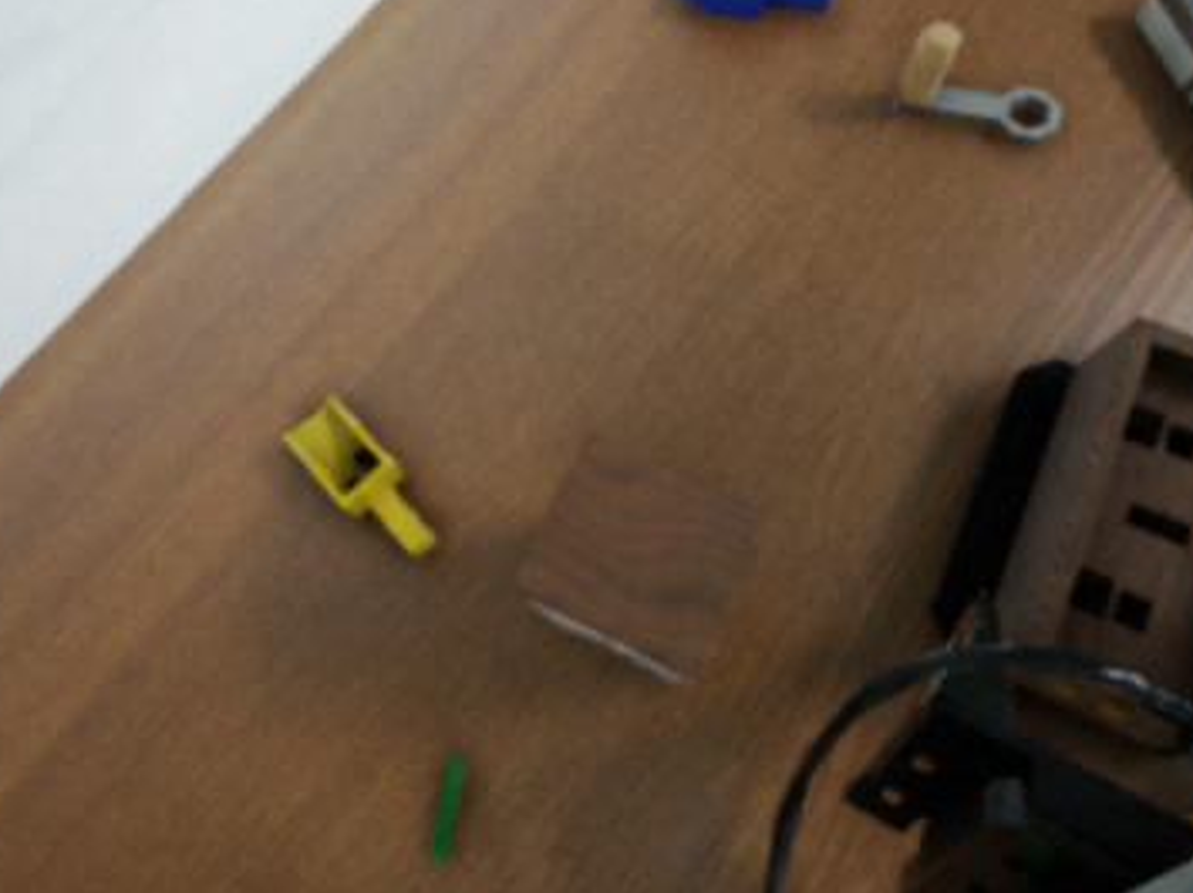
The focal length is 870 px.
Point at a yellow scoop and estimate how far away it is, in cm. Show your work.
Position in the image: (311, 439)
Endpoints: (310, 417), (424, 551)
Apparent size = sqrt((424 - 310)**2 + (551 - 417)**2) = 176 px
Physical size ~ 8.1 cm
Distance from the camera = focal length * physical size / apparent size = 870 * 8.1 / 176 = 40.0 cm
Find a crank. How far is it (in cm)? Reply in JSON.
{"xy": [914, 82], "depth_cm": 40.8}
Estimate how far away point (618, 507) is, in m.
0.251
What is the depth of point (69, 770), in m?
0.363
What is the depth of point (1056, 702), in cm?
32.8
